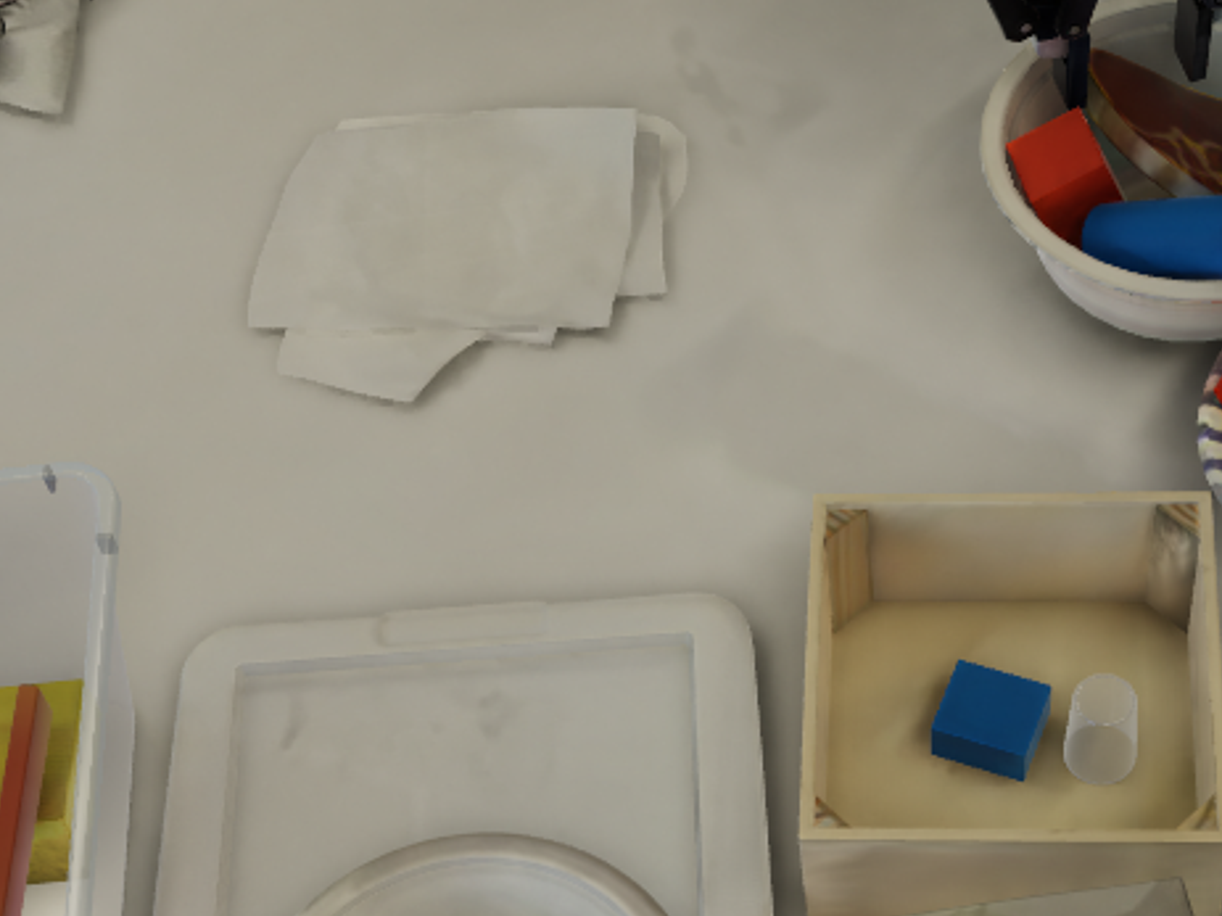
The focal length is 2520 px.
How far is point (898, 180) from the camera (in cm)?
100.1
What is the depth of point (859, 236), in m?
0.987
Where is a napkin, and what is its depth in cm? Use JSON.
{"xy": [489, 236], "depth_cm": 99.9}
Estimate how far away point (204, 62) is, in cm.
107.8
